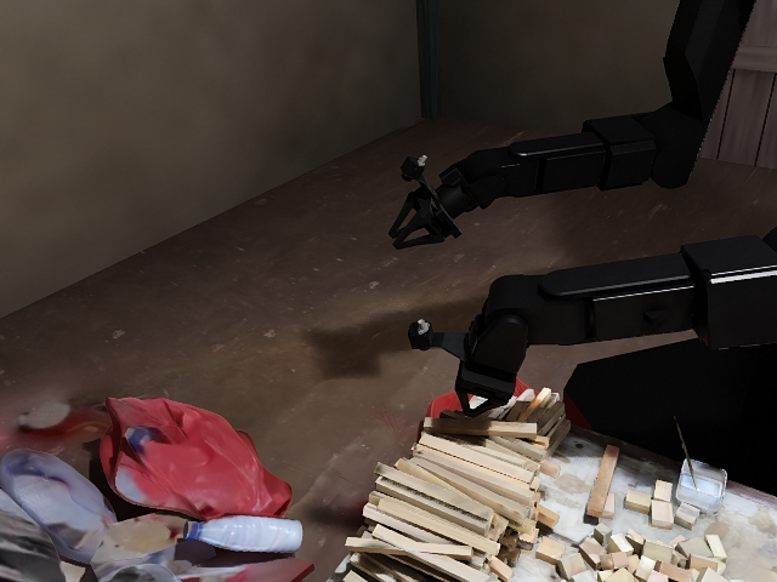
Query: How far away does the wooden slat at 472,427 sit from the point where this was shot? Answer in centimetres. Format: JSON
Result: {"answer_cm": 89.4}
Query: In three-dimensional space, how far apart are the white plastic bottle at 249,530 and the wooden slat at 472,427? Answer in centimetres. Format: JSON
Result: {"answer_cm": 54.6}
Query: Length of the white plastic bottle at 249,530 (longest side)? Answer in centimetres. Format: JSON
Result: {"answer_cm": 19.4}
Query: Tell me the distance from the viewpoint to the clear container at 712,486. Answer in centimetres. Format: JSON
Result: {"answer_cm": 88.4}
